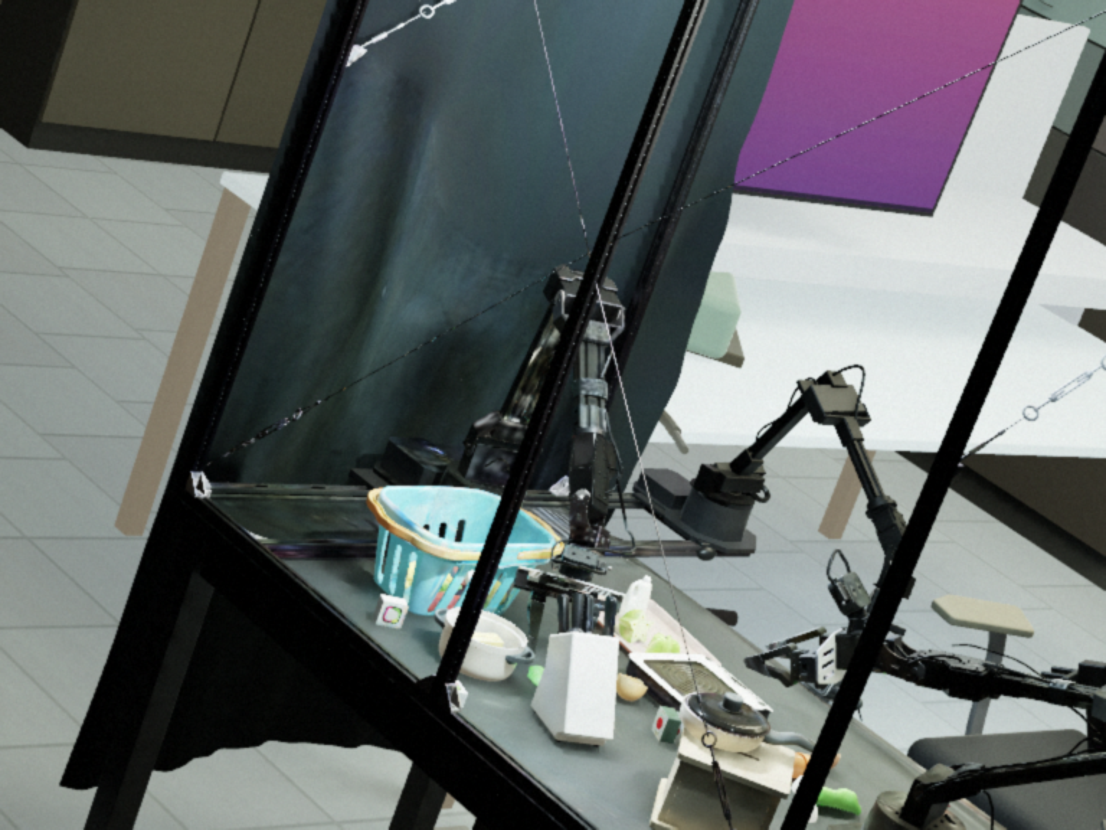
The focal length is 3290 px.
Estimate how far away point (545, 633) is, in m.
4.644
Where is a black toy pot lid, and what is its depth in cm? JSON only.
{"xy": [716, 709], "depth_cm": 418.3}
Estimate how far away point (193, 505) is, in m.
4.626
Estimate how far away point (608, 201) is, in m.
5.005
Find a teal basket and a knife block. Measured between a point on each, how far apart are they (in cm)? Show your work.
Teal basket: pixel (452, 505), depth ≈ 468.0 cm
Knife block: pixel (588, 690), depth ≈ 430.5 cm
Gap in the image plane ≈ 30.0 cm
Depth gap = 468.0 - 430.5 = 37.5 cm
Straight-line distance = √(gap in the image plane² + depth gap²) = √(30.0² + 37.5²) = 48.0 cm
